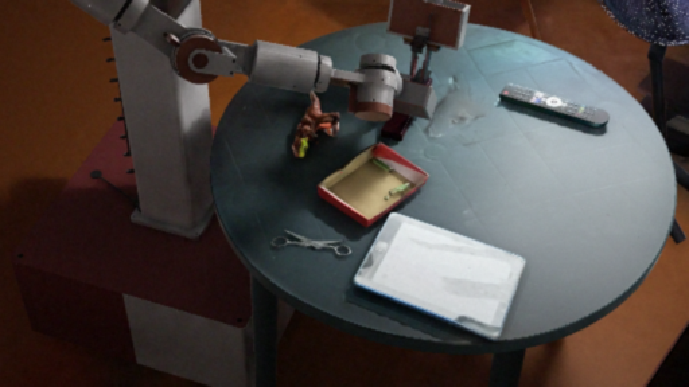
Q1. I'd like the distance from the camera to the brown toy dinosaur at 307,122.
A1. 2.13 meters

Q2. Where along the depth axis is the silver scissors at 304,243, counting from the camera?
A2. 1.93 meters

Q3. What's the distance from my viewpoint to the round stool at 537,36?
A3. 3.34 meters

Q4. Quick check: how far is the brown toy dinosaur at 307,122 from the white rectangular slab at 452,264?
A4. 0.45 meters

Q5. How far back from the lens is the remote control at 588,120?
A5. 2.15 meters

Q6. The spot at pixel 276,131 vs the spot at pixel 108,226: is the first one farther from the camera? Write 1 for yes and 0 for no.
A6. 0

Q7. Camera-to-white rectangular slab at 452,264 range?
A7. 1.88 meters

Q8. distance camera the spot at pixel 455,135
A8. 2.14 meters

